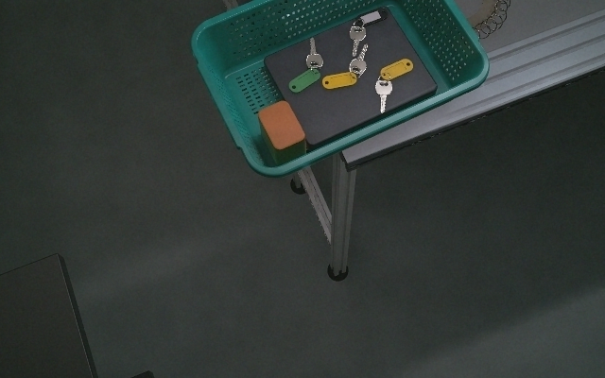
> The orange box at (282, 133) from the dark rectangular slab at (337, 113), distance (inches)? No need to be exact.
4 inches
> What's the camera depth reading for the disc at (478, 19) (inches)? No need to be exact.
43 inches
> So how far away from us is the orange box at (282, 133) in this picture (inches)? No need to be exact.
38 inches
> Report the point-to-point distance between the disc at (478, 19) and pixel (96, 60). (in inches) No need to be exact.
49 inches
